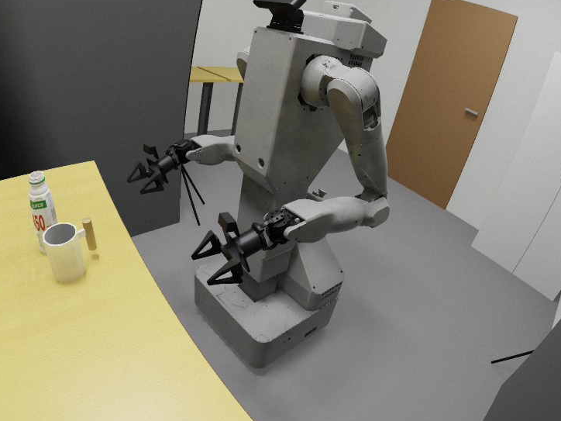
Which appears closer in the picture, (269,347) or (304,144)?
(304,144)

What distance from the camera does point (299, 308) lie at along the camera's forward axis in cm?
138.0

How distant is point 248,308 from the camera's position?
1332 mm

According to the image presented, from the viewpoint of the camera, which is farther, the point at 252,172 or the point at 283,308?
the point at 283,308

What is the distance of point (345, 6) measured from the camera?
2.987 feet

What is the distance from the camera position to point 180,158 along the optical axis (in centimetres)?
113.8

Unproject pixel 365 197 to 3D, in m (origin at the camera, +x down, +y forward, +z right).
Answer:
(-0.044, 1.090, 0.278)

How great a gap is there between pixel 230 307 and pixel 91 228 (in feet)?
2.50

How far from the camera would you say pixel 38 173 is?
638 millimetres

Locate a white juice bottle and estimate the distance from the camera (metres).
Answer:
(39,213), 0.643 metres

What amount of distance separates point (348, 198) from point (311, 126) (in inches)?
9.85

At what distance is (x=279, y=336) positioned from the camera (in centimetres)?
123.8

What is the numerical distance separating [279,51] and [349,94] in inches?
8.98

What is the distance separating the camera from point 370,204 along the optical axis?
1.04m

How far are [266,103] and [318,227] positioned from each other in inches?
14.91

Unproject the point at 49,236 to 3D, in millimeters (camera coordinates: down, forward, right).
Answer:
(49, 630, -513)

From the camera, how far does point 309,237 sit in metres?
0.86

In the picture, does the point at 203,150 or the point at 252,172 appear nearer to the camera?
the point at 252,172

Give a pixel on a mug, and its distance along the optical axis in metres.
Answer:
(60, 246), 0.594 metres
